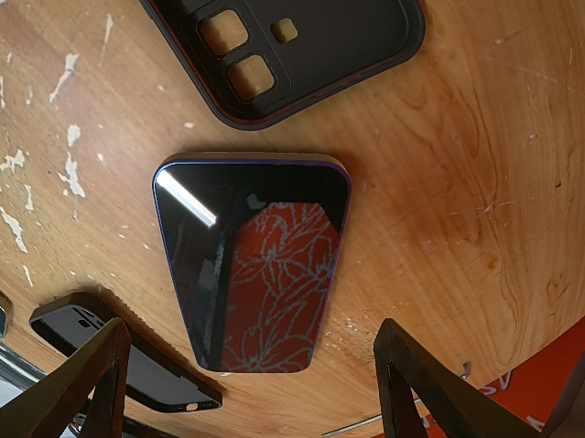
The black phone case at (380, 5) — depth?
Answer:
7.9 cm
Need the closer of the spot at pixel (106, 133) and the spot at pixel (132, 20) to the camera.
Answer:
the spot at pixel (132, 20)
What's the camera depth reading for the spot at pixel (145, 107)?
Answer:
9.4 cm
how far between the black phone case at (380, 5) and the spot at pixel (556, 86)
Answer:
10.0 cm
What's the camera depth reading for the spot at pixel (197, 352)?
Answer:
16.2 cm
